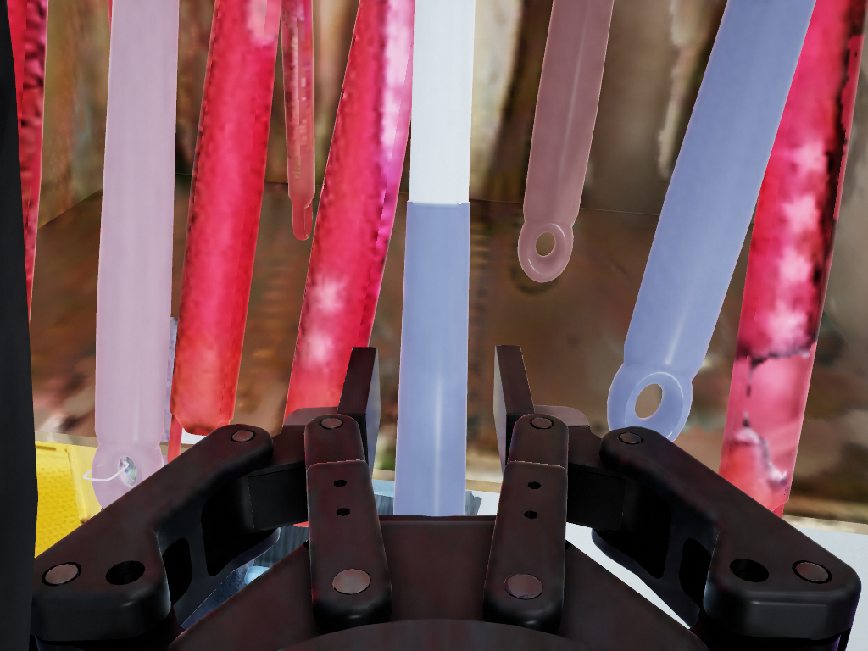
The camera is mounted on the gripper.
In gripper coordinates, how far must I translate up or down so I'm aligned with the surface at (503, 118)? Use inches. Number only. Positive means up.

1.2

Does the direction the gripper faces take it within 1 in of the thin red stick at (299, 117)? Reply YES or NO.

NO.

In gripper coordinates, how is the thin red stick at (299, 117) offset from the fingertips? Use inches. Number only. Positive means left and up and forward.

2.4, 1.8, 6.7

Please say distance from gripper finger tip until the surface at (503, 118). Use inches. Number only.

10.9

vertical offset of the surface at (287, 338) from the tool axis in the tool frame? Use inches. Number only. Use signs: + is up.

-1.1

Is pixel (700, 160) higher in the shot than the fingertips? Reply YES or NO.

YES.

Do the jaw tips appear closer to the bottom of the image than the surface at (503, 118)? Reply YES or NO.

YES.

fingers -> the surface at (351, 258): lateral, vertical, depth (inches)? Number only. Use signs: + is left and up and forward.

0.9, 1.2, 0.6

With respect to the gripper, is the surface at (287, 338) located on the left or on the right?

left

